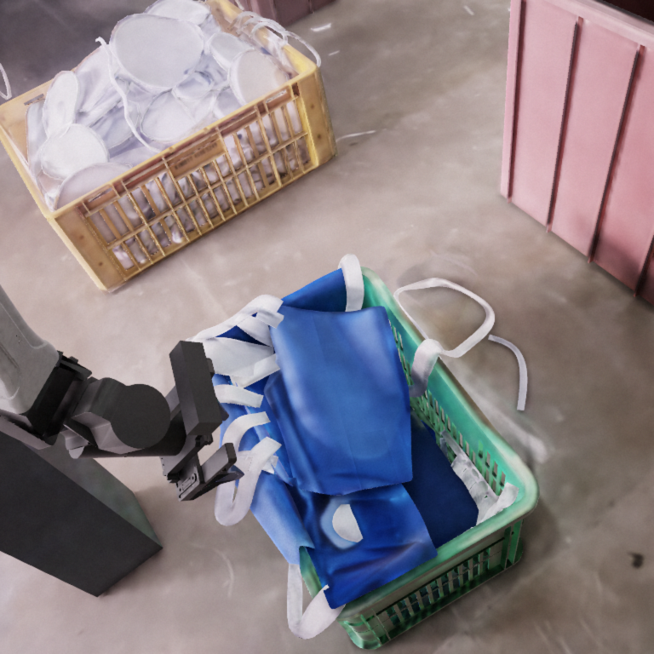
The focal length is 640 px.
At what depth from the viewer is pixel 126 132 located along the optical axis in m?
1.504

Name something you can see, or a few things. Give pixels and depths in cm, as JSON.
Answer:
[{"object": "blue tote bag", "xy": [363, 538], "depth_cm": 92.1}, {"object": "white strap", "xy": [469, 345], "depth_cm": 121.7}, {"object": "yellow plastic crate", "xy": [105, 276], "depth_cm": 154.4}, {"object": "plain blue fabric", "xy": [355, 390], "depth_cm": 102.6}]

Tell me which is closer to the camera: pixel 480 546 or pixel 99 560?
pixel 480 546

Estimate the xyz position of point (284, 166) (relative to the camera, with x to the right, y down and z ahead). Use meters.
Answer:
(-0.109, -0.417, 1.656)

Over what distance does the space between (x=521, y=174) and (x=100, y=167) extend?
93.5cm

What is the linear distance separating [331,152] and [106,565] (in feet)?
3.714

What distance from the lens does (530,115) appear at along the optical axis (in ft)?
4.159

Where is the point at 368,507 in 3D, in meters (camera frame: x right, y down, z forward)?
(0.062, 0.270, 0.952)

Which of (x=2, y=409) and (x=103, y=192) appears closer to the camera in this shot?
(x=2, y=409)

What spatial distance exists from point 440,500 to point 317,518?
0.662 ft

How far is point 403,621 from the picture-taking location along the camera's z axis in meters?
1.019

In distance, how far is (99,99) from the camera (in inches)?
58.04

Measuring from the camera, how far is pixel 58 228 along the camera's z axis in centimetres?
138.2

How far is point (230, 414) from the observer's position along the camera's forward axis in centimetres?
98.9

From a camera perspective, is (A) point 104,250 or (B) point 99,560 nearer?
(B) point 99,560

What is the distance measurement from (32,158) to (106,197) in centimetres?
27.4

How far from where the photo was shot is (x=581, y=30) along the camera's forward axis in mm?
1043

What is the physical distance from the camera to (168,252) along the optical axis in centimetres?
160.7
